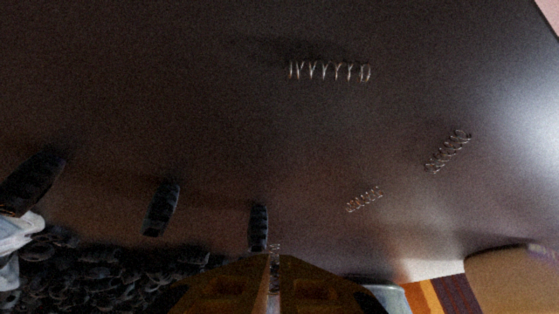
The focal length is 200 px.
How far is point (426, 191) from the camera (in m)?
0.098
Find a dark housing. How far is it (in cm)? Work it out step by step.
Location: (155, 210)
Edge pixels: (150, 236), (171, 183)
Size in the image = √((171 − 150)² + (236 − 183)²) = 57 px
Physical size ≈ 2.1 cm
Depth = focal length × physical size / size in the image = 200 × 2.1 / 57 = 7.4 cm
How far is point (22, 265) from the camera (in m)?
0.152
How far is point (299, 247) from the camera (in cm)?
15.9
